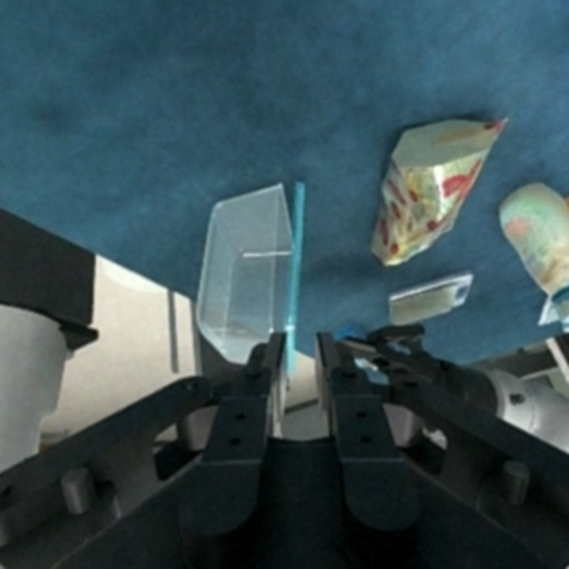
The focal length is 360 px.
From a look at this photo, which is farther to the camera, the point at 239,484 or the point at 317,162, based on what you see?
the point at 317,162

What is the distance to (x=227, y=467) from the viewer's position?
6.3 centimetres

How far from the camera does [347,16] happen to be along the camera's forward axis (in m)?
0.211

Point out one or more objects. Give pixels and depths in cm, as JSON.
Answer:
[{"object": "digital scale", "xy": [421, 307], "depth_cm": 53.2}]

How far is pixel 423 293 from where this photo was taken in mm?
494

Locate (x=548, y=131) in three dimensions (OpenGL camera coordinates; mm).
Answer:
(229, 129, -301)

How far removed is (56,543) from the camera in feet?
0.217

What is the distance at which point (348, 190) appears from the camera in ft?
1.063

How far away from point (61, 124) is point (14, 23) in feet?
0.171

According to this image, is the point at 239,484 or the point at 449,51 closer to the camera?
the point at 239,484

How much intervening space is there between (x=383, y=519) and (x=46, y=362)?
1.452 feet

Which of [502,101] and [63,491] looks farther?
[502,101]

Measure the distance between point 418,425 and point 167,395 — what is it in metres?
0.074

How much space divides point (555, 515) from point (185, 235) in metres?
0.324

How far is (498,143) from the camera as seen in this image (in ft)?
0.997

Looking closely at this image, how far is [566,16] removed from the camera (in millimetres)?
225

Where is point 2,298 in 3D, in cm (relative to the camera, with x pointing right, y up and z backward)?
(-27.2, -1.8, -38.0)

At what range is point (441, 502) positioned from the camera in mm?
62
